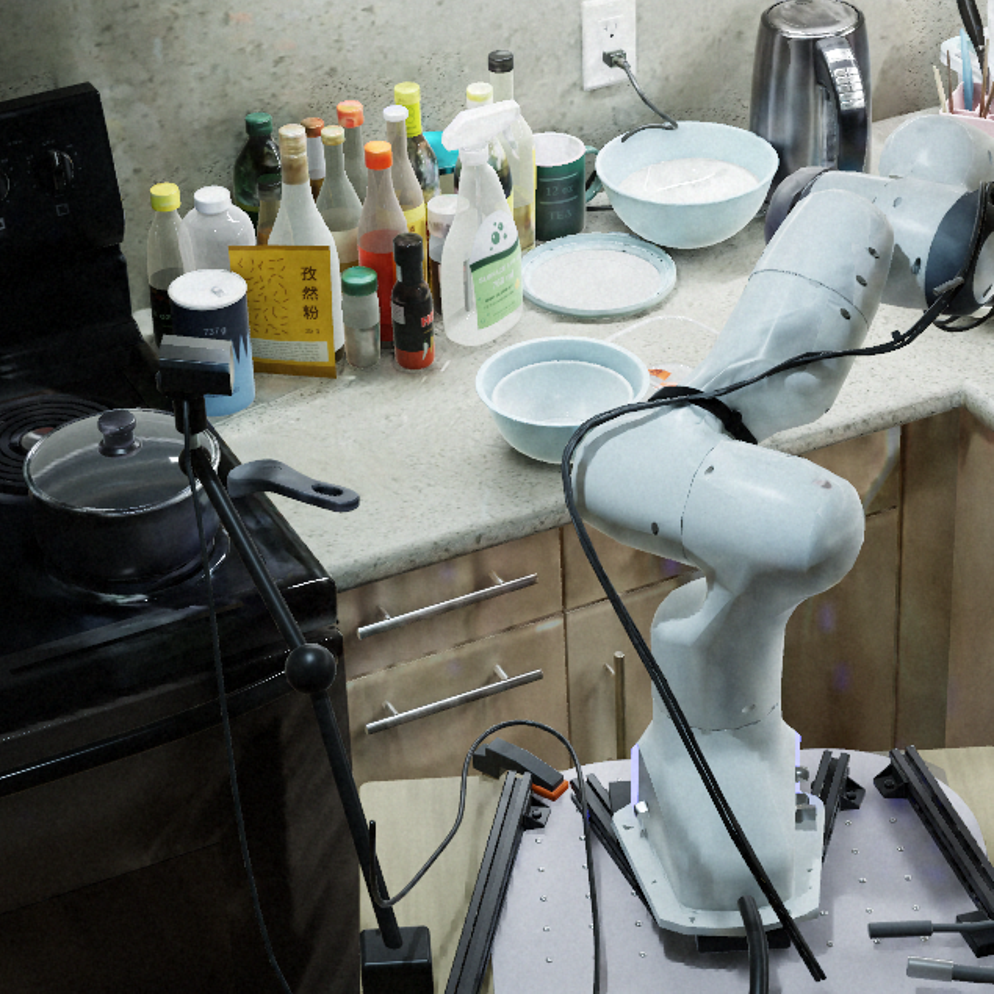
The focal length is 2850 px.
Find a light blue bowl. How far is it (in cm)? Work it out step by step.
Pixel: (650, 151)
Endpoints: (602, 185), (770, 185)
Span in the image = 770 - 602 = 168 px
Actual span ≈ 19.8 cm
Depth = focal length * actual span / span in the image = 2850 * 19.8 / 168 = 335.9 cm
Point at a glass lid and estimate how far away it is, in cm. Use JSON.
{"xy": [66, 460], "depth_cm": 280.3}
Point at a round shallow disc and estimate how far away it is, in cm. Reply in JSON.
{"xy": [551, 274], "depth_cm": 339.4}
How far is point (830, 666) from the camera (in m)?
3.305
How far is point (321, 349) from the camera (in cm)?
320.3
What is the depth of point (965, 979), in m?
2.346
